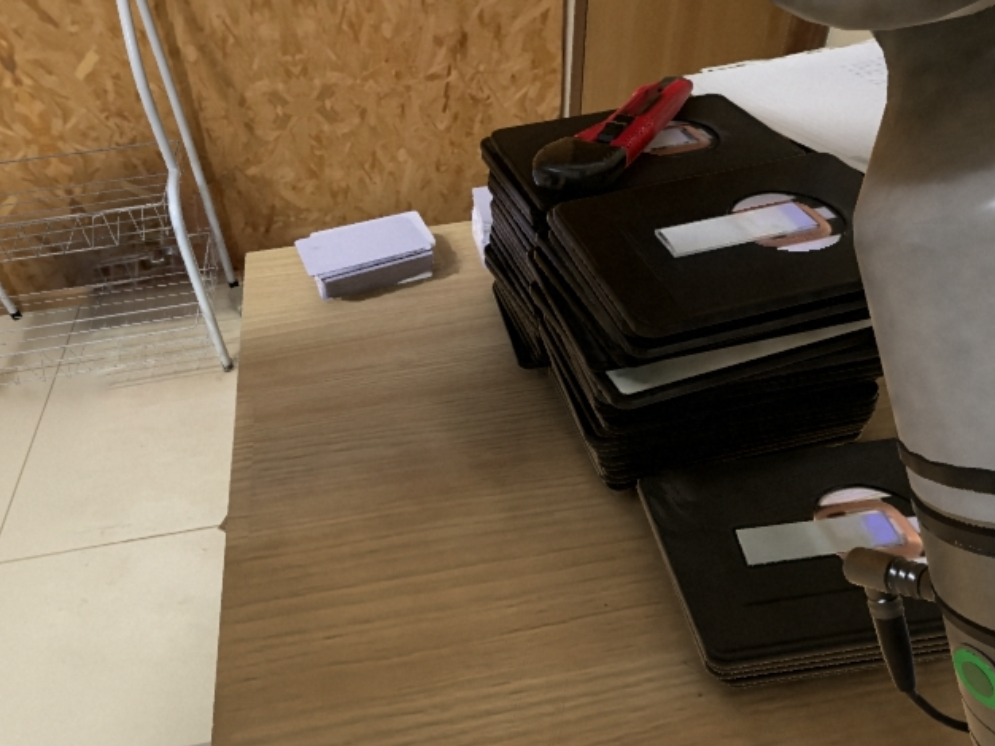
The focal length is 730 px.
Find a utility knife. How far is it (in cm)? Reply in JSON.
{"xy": [636, 128], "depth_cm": 39.4}
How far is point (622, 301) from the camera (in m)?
0.294
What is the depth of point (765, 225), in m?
0.323
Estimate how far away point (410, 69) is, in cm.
167.8
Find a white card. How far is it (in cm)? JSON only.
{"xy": [340, 255], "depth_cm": 52.6}
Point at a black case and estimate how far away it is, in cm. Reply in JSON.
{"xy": [631, 266], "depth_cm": 31.0}
